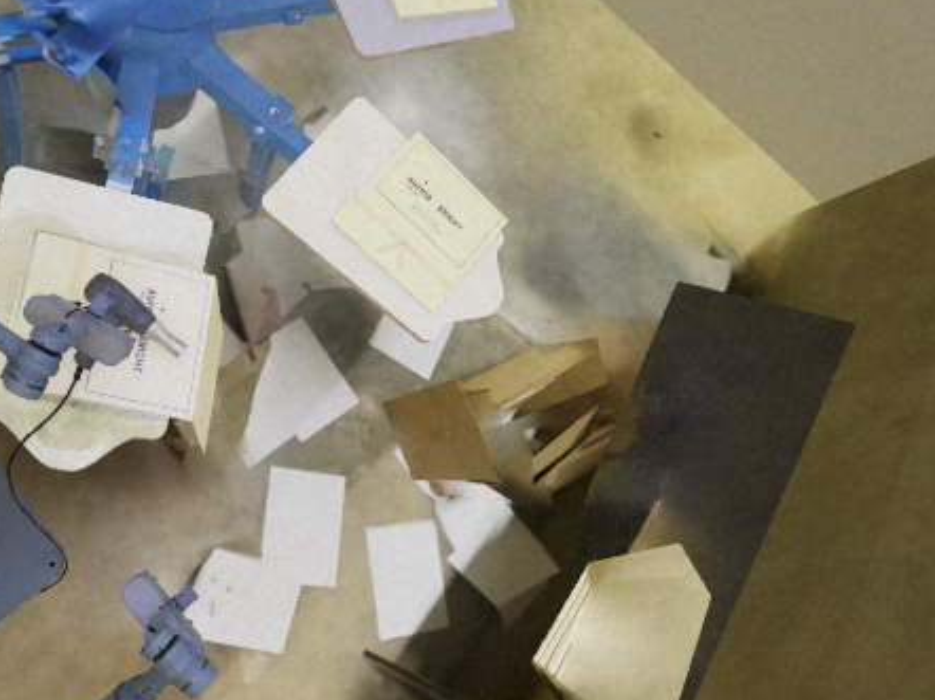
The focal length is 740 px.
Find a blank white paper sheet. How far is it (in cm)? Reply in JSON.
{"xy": [307, 502], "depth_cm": 240.1}
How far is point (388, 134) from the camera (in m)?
1.71
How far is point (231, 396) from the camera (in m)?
2.39
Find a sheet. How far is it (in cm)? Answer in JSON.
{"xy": [508, 561], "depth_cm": 260.2}
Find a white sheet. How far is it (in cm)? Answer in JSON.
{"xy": [409, 563], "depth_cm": 247.4}
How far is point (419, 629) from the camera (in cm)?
243.6
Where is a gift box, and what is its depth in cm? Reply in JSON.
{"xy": [390, 214], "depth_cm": 164.5}
